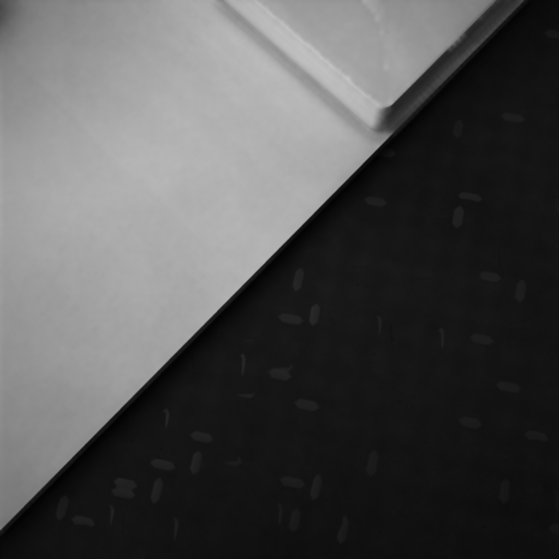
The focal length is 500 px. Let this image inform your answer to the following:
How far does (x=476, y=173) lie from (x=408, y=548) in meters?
0.100

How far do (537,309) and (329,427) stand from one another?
0.208 ft

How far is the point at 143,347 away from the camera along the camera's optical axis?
12.7 cm

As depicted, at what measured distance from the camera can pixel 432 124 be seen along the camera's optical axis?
0.142 m

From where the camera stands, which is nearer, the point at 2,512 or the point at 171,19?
the point at 2,512

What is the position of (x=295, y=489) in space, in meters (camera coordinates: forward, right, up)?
(0.127, 0.004, -0.053)

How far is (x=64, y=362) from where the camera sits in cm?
12.7

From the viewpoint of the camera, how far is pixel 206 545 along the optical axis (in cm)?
12.6

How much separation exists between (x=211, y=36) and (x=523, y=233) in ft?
0.334

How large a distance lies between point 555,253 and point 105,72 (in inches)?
5.23

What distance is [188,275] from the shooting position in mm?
130

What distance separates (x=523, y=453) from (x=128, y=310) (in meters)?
0.107

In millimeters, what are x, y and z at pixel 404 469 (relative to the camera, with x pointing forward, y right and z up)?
(128, 32, -48)

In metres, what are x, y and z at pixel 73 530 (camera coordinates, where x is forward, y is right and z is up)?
(0.127, -0.052, -0.064)

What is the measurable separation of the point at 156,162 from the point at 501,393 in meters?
0.109

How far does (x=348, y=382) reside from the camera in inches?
5.17

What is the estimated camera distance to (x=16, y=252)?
0.433 feet

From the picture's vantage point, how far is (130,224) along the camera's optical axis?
132 mm

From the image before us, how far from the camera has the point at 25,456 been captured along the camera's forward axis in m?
0.123
